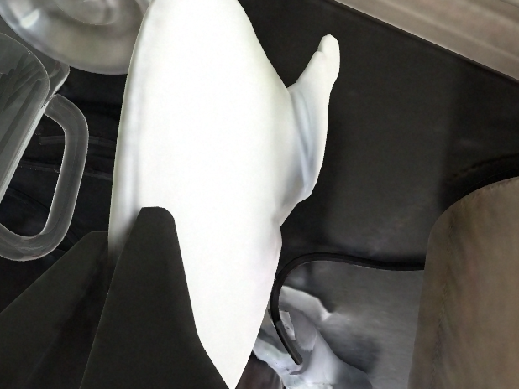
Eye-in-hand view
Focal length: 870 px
<question>Along the approach direction, how far must the gripper still advance to reach the small round saucer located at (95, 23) in meters?</question>
<answer>0.304 m</answer>
<question>The small round saucer sits on which side of the fingers, left or right?</question>
<answer>left</answer>
